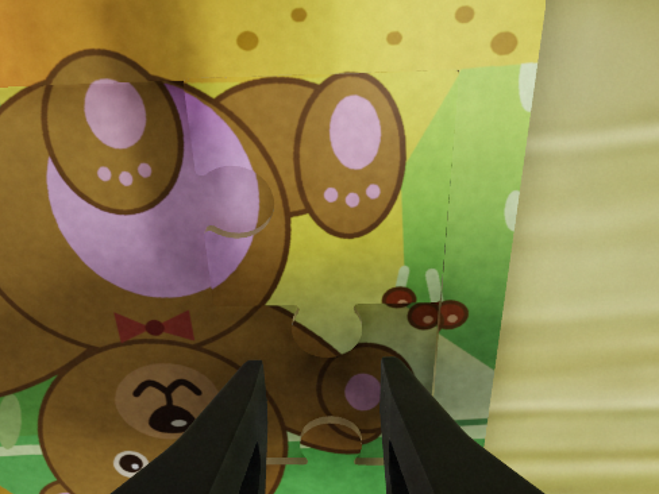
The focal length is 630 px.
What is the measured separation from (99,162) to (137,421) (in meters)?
0.059

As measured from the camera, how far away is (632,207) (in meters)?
0.111

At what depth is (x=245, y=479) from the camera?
0.102 m

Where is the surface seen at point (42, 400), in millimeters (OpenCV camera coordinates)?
(-60, 32, 128)

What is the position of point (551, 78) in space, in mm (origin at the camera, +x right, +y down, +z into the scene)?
(35, -26, 100)

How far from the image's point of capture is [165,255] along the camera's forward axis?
0.364ft

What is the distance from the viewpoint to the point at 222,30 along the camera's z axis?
0.090 metres

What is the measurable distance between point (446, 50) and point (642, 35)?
3.1 cm

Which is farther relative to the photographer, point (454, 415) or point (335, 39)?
point (454, 415)

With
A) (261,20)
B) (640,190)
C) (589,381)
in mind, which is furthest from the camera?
(589,381)

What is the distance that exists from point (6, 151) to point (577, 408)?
12.1 centimetres

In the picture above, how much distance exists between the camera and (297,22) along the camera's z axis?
0.090m

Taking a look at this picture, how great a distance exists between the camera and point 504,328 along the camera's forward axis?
4.89 inches

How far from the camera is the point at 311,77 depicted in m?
0.093

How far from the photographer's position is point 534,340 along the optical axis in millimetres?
126

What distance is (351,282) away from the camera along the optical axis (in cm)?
11.2

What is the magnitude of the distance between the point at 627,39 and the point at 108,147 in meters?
0.082

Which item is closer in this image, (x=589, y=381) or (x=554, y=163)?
(x=554, y=163)

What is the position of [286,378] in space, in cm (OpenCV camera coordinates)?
(-0.9, 2.6, 12.6)

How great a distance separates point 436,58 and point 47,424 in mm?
107

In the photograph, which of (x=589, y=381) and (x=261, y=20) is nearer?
(x=261, y=20)

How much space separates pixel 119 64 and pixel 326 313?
0.179 ft

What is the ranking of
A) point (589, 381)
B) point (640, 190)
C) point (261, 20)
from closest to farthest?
point (261, 20), point (640, 190), point (589, 381)
